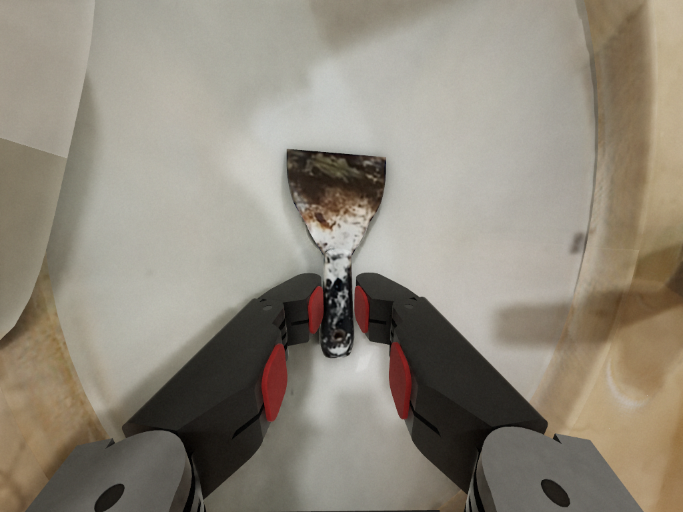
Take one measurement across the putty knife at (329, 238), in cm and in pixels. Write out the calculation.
True size: about 18.7 cm
Edge pixels: (320, 347), (337, 153)
Size in the image = sqrt((337 - 320)^2 + (347 - 153)^2) = 195 px
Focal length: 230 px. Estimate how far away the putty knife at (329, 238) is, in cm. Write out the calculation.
Distance = focal length * true size / size in the image = 230 * 18.7 / 195 = 22.1 cm
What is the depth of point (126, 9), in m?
0.111
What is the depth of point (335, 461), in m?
0.181
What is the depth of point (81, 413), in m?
0.104
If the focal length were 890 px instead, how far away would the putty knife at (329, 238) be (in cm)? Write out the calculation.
Distance = focal length * true size / size in the image = 890 * 18.7 / 195 = 85.3 cm
